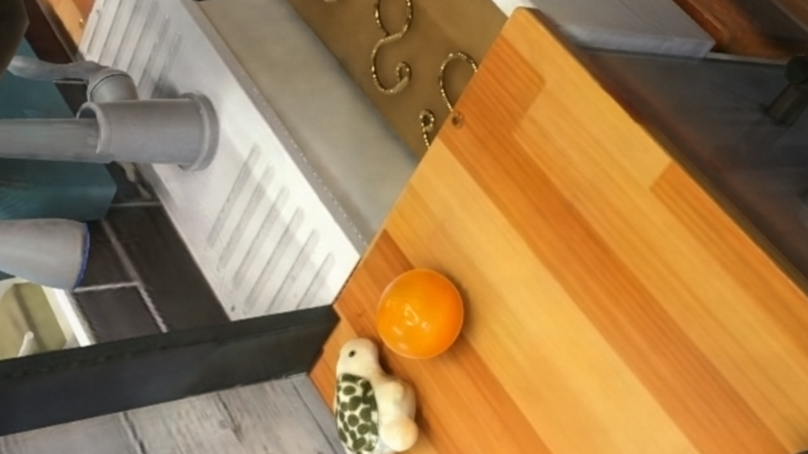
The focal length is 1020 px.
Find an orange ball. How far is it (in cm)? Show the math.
Position in the image: (407, 329)
Edges: (419, 269), (419, 358)
Size in the image = 358 - 269 = 89 px
Actual size: about 4.2 cm
Distance from the camera = focal length * actual size / size in the image = 1020 * 4.2 / 89 = 48.1 cm
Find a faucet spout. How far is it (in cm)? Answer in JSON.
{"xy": [47, 250], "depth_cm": 50.5}
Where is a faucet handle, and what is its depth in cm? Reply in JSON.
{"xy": [20, 68], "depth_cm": 61.2}
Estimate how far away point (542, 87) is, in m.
0.451
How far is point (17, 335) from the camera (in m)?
2.195
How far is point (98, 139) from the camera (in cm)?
60.1
